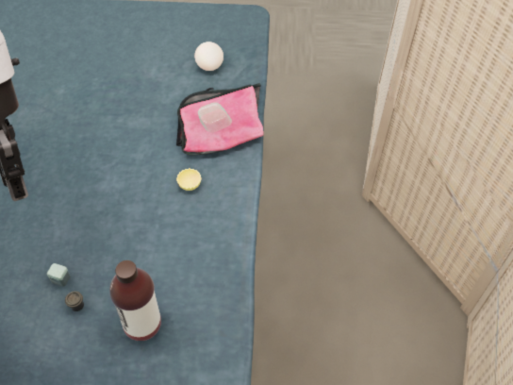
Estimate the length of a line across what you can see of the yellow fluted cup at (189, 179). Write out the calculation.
Actual size ≈ 4.5 cm
Endpoints: (177, 179), (200, 179)
Apparent size = 200 - 177 = 23 px
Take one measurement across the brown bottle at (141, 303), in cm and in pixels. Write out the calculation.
Actual size ≈ 6.3 cm
Endpoints: (117, 311), (156, 299)
Apparent size = √((156 - 117)² + (311 - 299)²) = 41 px
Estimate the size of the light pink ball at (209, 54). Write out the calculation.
Actual size ≈ 6.3 cm
Endpoints: (209, 41), (209, 70)
Apparent size = 70 - 41 = 29 px
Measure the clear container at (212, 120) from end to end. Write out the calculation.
Actual size ≈ 5.8 cm
Endpoints: (207, 104), (220, 130)
Apparent size = √((220 - 207)² + (130 - 104)²) = 29 px
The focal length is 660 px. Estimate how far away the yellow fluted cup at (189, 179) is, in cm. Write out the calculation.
Depth = focal length × actual size / apparent size = 660 × 4.5 / 23 = 129.1 cm
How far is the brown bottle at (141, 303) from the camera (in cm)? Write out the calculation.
Depth = focal length × actual size / apparent size = 660 × 6.3 / 41 = 101.4 cm
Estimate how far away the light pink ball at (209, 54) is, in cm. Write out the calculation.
Depth = focal length × actual size / apparent size = 660 × 6.3 / 29 = 143.4 cm
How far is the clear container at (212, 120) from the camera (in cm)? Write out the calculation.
Depth = focal length × actual size / apparent size = 660 × 5.8 / 29 = 132.0 cm
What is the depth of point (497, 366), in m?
1.51
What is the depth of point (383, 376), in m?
1.85
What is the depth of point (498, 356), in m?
1.53
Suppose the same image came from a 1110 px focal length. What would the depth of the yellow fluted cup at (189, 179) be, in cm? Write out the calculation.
Depth = focal length × actual size / apparent size = 1110 × 4.5 / 23 = 217.2 cm
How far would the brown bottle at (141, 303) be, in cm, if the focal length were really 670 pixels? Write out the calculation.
Depth = focal length × actual size / apparent size = 670 × 6.3 / 41 = 103.0 cm
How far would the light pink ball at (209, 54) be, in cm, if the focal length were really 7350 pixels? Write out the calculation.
Depth = focal length × actual size / apparent size = 7350 × 6.3 / 29 = 1596.7 cm
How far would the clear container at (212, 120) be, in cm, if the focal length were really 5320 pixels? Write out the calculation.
Depth = focal length × actual size / apparent size = 5320 × 5.8 / 29 = 1064.0 cm
